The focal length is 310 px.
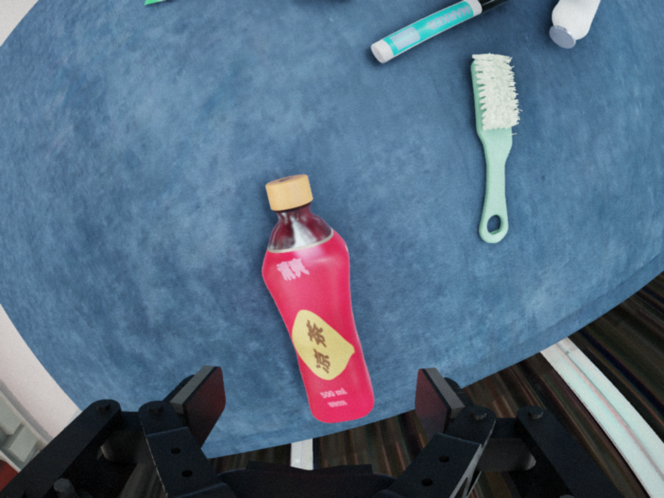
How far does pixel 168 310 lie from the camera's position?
277mm

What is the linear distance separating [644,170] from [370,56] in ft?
1.21

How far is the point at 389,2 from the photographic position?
0.614 feet

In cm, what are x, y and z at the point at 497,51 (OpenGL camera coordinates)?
(14.1, 16.8, -20.1)

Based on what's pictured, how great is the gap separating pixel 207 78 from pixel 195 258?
154 mm

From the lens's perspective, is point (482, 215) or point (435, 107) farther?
point (482, 215)

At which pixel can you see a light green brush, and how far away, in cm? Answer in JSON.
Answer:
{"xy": [497, 104], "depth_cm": 19.6}

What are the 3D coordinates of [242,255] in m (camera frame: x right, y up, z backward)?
(-0.077, -0.005, -0.259)

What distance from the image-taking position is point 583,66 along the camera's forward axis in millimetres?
201

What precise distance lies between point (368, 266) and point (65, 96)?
336 mm

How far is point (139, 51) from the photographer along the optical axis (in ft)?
0.62

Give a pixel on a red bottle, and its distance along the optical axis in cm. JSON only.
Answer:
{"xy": [307, 294], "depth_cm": 20.8}

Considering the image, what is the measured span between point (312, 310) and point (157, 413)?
0.468ft

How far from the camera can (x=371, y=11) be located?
0.19 m

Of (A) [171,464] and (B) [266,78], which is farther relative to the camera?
(B) [266,78]

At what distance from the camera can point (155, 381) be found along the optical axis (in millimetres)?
314

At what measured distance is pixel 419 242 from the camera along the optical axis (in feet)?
0.86

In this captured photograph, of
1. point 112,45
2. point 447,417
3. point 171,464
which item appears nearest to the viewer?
point 171,464

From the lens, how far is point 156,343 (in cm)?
29.2
